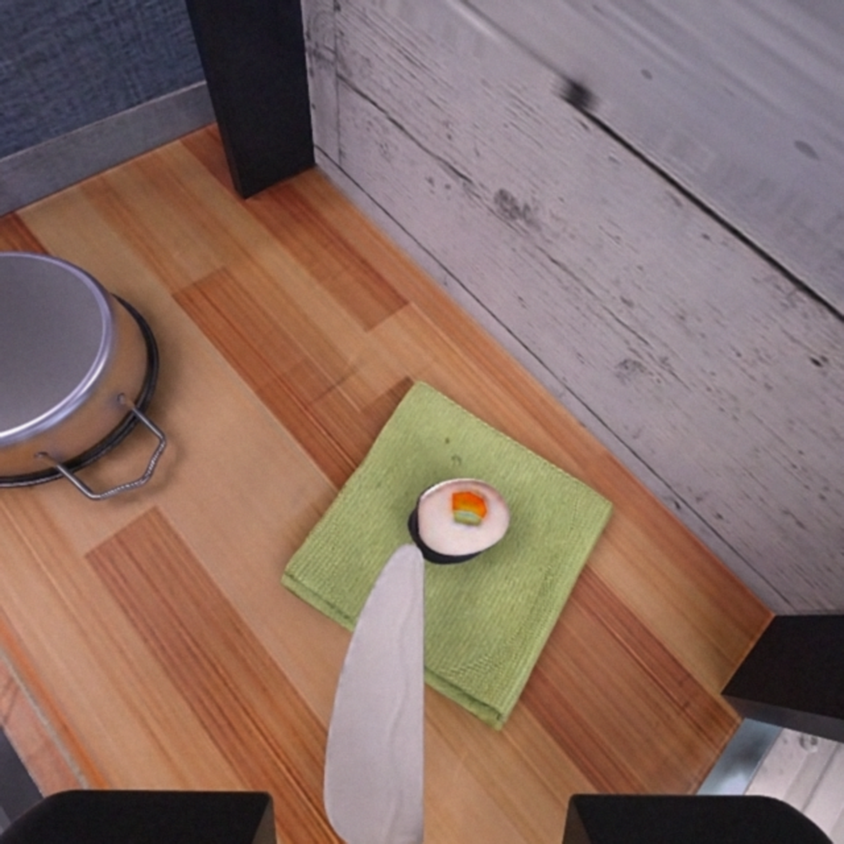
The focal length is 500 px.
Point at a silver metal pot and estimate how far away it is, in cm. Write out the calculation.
Pixel: (75, 373)
Opposite edges: (83, 270), (83, 494)
Size in the image = 494 − 270 = 224 px
Real size ≈ 9.0 cm
Depth = focal length × real size ÷ size in the image = 500 × 9.0 ÷ 224 = 20.1 cm
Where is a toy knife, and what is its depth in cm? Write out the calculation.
Pixel: (355, 801)
Opposite edges: (336, 693), (424, 694)
Size in the image = √((424 − 336)² + (694 − 693)²) = 88 px
Real size ≈ 2.4 cm
Depth = focal length × real size ÷ size in the image = 500 × 2.4 ÷ 88 = 13.6 cm
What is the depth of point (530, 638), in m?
0.20
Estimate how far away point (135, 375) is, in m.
0.21
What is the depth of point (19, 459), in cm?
18.5
